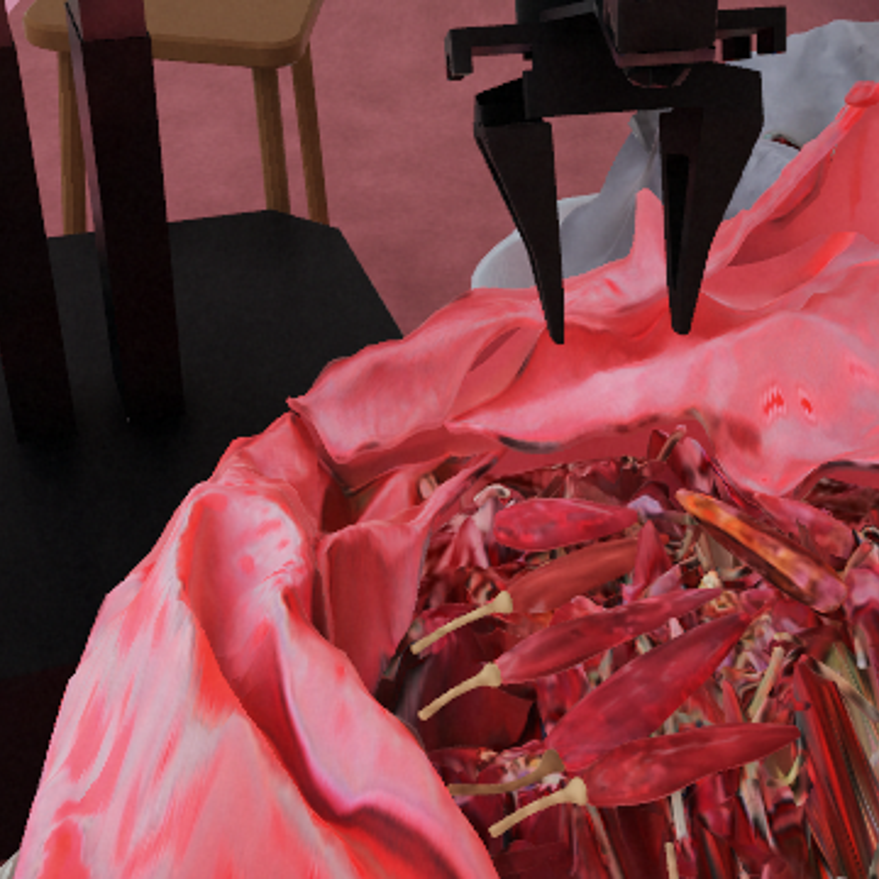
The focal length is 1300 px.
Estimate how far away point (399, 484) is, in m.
0.658
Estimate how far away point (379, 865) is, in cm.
41.4
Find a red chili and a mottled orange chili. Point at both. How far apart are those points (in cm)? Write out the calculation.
Red chili: pixel (523, 658), depth ≈ 53.1 cm
Mottled orange chili: pixel (775, 553), depth ≈ 55.0 cm
Gap across the image ≈ 11.4 cm
Depth gap = 55.0 - 53.1 = 1.9 cm
Total distance = √(gap across the image² + depth gap²) = √(11.4² + 1.9²) = 11.6 cm
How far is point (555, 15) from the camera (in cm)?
37.8
